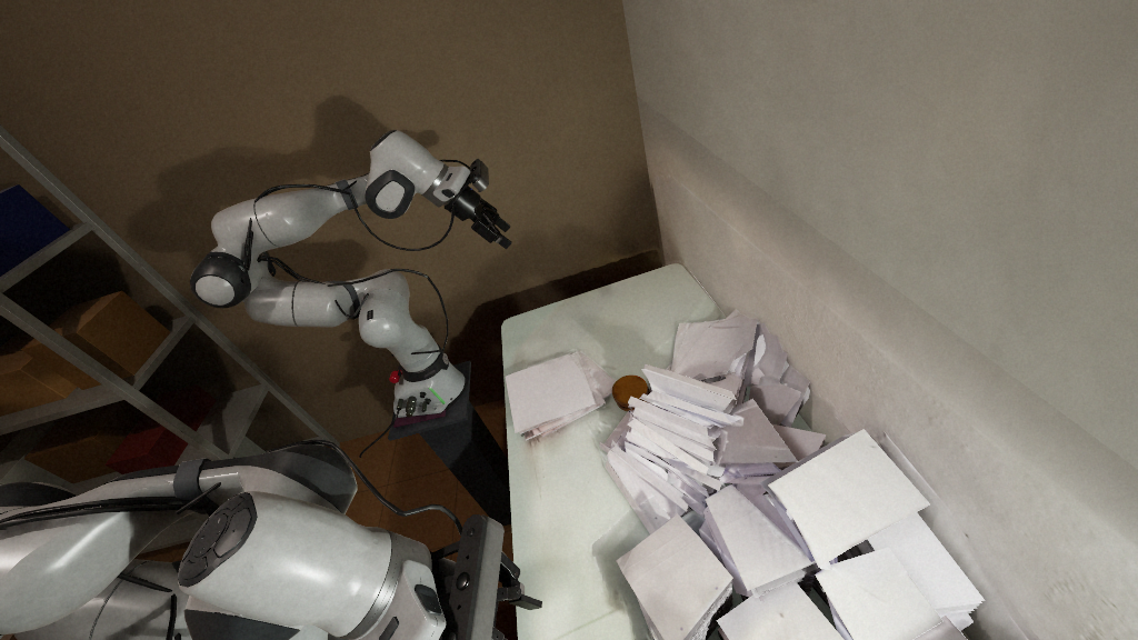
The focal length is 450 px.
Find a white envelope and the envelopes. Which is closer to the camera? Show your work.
White envelope: pixel (839, 498), depth ≈ 68.3 cm
Envelopes: pixel (756, 433), depth ≈ 83.9 cm
Compare the depths: 68.3 < 83.9
Closer: white envelope
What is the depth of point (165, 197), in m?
1.472
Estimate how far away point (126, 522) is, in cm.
45.1
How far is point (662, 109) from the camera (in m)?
1.242
